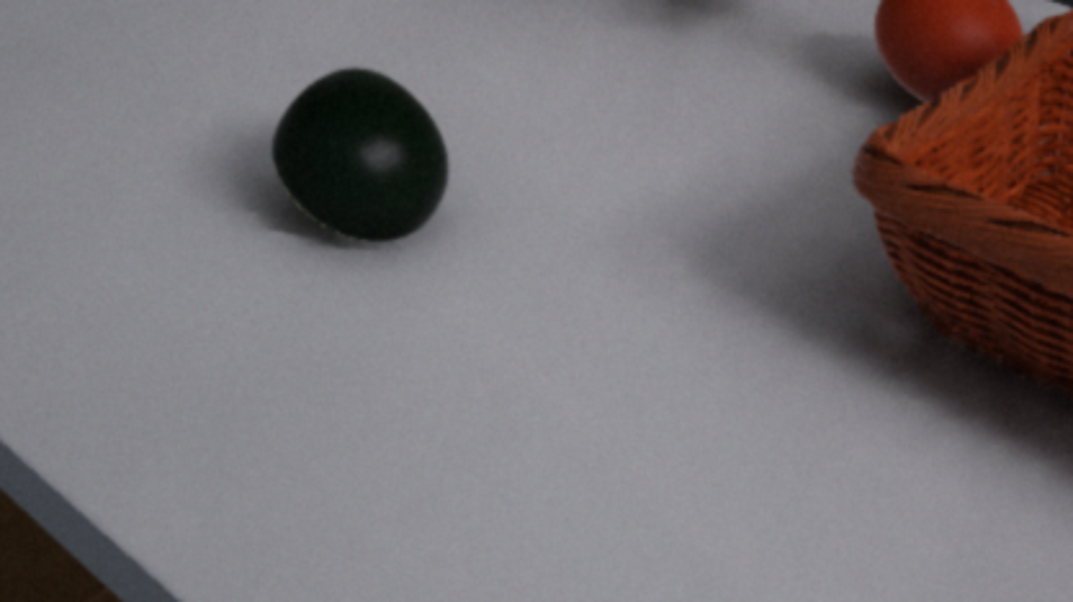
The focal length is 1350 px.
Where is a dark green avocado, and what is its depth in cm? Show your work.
Pixel: (333, 132)
Opposite edges: (301, 95), (427, 221)
Size in pixels = √((427 − 301)² + (221 − 95)²) = 178 px
Actual size ≈ 5.9 cm
Distance from the camera = focal length × actual size / size in pixels = 1350 × 5.9 / 178 = 44.7 cm
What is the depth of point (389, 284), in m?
0.438
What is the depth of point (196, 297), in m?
0.423
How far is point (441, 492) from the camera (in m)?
0.363
